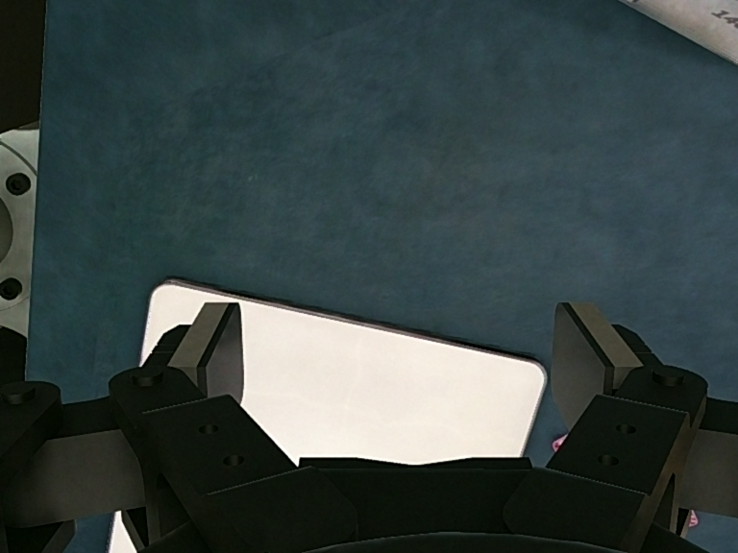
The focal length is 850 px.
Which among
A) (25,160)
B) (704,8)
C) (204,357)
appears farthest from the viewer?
(25,160)

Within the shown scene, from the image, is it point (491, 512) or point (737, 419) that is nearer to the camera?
point (491, 512)

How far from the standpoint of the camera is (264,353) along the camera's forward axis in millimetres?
457

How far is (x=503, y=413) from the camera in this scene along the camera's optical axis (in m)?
0.466

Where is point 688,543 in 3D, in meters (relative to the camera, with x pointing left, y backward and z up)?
(-0.036, -0.095, -0.030)

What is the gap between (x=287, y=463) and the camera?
9.9 centimetres

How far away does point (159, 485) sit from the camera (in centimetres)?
11.1

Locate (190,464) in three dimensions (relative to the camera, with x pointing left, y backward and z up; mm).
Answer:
(21, -99, -22)

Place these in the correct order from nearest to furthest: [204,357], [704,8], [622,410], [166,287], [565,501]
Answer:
[565,501], [622,410], [204,357], [704,8], [166,287]

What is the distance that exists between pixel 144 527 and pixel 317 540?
0.058 m

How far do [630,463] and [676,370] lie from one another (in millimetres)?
40

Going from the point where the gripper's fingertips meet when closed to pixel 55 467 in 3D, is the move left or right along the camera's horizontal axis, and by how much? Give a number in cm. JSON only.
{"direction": "left", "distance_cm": 5.3}

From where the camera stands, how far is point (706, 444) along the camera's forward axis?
5.07 inches

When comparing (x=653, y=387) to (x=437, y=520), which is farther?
(x=653, y=387)

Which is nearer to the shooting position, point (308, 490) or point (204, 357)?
point (308, 490)

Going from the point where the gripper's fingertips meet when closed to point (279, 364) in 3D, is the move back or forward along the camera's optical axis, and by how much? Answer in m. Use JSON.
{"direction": "forward", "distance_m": 0.279}

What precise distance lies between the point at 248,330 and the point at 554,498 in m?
0.375

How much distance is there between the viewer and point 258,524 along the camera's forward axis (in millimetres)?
83

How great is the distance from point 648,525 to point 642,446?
0.011m

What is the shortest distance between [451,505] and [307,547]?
2.7cm

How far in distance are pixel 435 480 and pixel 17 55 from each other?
621 mm

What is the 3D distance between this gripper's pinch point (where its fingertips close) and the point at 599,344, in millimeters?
45

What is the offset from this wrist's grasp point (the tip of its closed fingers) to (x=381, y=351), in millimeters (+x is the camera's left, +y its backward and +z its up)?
(0, -276, -26)

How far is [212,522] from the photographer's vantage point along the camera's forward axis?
89 millimetres

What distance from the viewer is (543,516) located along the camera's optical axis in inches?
3.31

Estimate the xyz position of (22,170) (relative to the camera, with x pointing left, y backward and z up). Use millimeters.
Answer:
(389, -951, 119)

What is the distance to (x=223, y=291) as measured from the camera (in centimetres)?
44.7
